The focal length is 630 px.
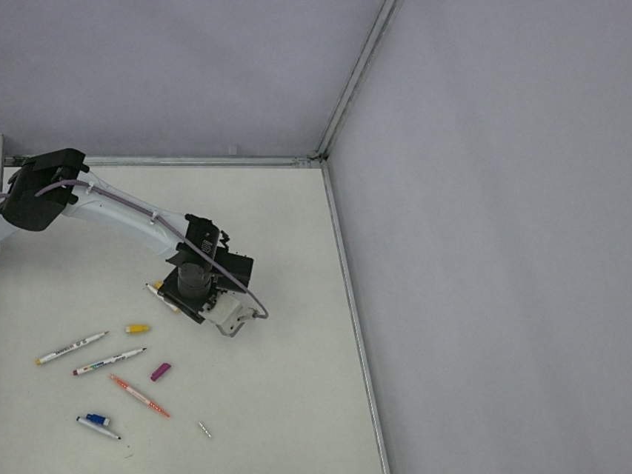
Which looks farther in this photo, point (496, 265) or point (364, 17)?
point (364, 17)

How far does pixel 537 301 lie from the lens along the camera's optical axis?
0.818 metres

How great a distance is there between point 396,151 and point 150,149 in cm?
61.2

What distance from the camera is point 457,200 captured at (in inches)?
39.25

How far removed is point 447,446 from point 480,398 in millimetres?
149

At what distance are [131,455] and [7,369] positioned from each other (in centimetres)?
27.3

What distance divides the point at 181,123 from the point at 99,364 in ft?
1.831

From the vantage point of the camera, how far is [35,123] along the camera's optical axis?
1327 mm

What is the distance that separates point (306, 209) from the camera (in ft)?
4.760

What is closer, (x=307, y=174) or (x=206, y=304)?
(x=206, y=304)

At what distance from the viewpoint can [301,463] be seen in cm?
118.5

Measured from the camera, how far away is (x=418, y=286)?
1.132 meters

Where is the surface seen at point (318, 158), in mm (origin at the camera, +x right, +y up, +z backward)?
(7, 195, -1575)

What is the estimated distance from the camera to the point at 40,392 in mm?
1119

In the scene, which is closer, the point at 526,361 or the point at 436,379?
the point at 526,361

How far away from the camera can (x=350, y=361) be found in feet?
4.285

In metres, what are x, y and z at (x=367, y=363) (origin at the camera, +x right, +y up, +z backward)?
(0.108, -0.267, -1.337)
